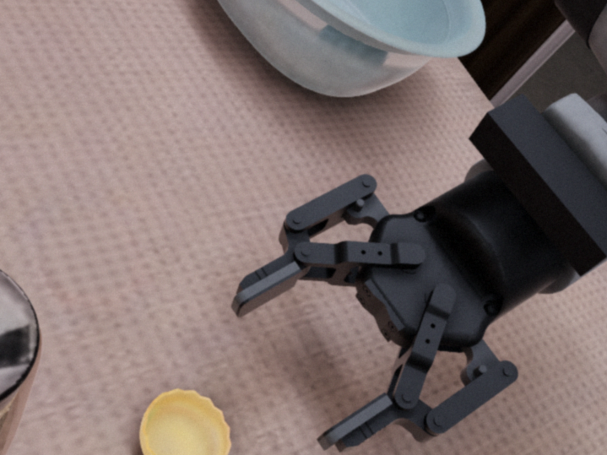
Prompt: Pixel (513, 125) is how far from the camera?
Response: Approximately 40.2 centimetres

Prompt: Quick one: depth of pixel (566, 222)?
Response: Approximately 39.2 centimetres

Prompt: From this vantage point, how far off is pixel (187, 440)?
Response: Approximately 41.6 centimetres

